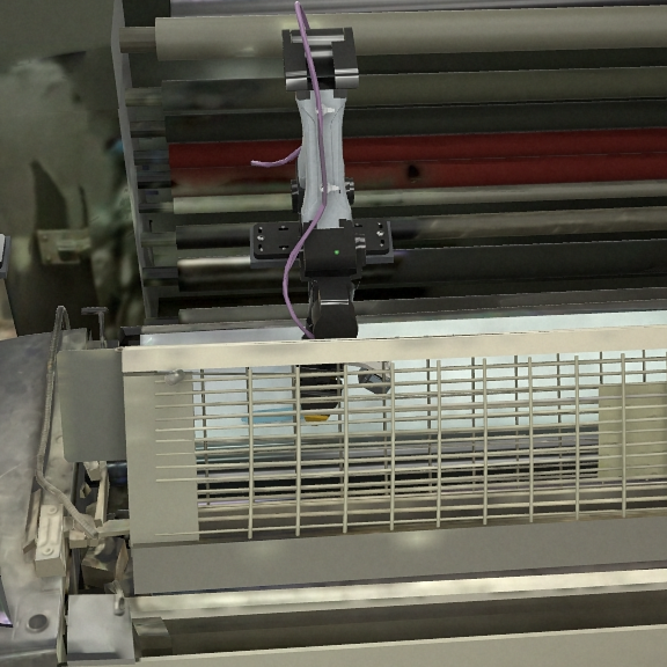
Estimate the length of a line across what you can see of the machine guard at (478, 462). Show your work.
Physical span ≈ 27.8 cm
Opposite edges: (472, 333), (484, 571)
Apparent span = sqrt((484 - 472)^2 + (571 - 333)^2) = 238 px
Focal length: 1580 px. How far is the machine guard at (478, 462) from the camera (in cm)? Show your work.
Depth = focal length * physical span / apparent span = 1580 * 27.8 / 238 = 184.6 cm
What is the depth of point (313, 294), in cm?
206.0
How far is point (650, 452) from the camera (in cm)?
188.7
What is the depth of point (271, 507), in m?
1.829
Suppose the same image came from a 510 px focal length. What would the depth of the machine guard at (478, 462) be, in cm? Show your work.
Depth = focal length * physical span / apparent span = 510 * 27.8 / 238 = 59.6 cm
